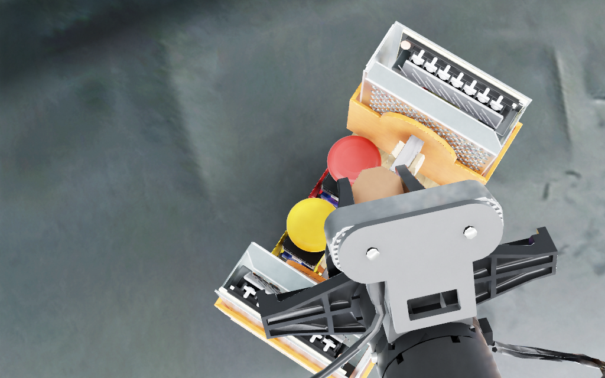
The spot at pixel [176, 186] is how far from the camera? Round it.
81 cm
how far apart the spot at pixel [299, 171] and the spot at pixel [176, 126]
Round it.
12 cm
What depth would a depth sensor at the camera report for the spot at pixel [176, 126]? Round it.
82 cm
So how far away from us is the spot at pixel [348, 242] in this picture? Round it.
40 cm
From the camera, how far is the spot at pixel [130, 126]? Round it.
82 cm
From this vantage point, how far off is the spot at pixel [107, 299]? Round it.
78 cm
